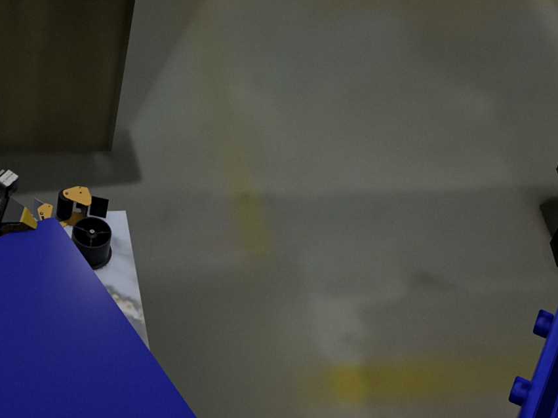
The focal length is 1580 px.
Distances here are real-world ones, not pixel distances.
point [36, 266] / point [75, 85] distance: 1.3 m
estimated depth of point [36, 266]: 2.8 m
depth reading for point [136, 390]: 2.6 m
